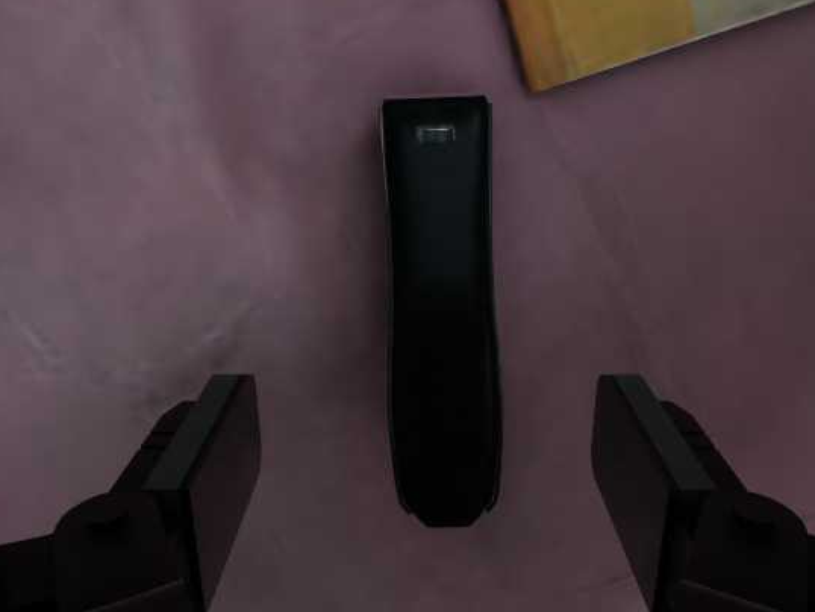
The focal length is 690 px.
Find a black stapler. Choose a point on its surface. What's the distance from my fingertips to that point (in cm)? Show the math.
Where the fingertips would meet: at (426, 420), depth ≈ 13.1 cm
Black stapler: at (437, 303), depth ≈ 18.1 cm
Ahead = object depth - fingertip depth = 18.1 - 13.1 = 5.0 cm
Right of the fingertips ≈ 0.3 cm
Down from the fingertips ≈ -2.0 cm
Total distance = sqrt(ahead^2 + right^2 + down^2) = sqrt(5.0^2 + 0.3^2 + (-2.0)^2) = 5.4 cm
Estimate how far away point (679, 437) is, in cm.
10.6
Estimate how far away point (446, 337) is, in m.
0.182
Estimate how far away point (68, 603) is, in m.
0.074
